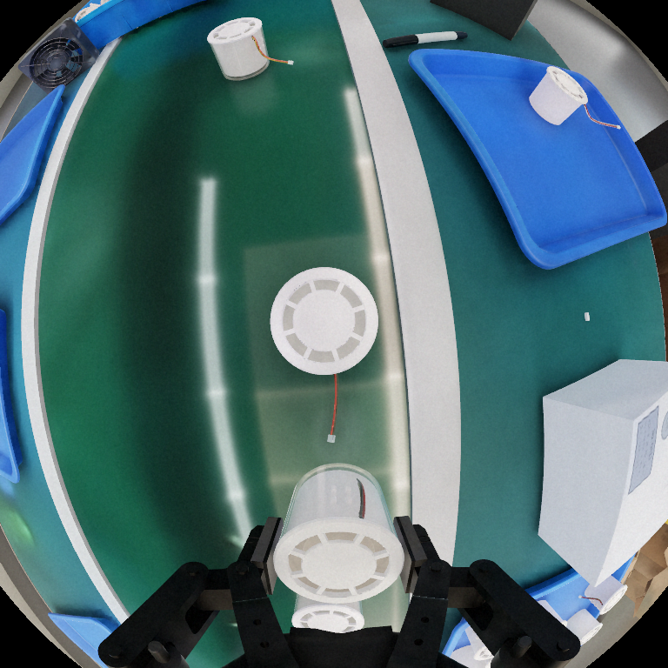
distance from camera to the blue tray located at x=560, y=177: 20 centimeters
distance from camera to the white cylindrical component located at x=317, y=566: 10 centimeters
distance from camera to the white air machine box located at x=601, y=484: 12 centimeters
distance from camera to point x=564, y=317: 20 centimeters
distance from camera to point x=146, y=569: 20 centimeters
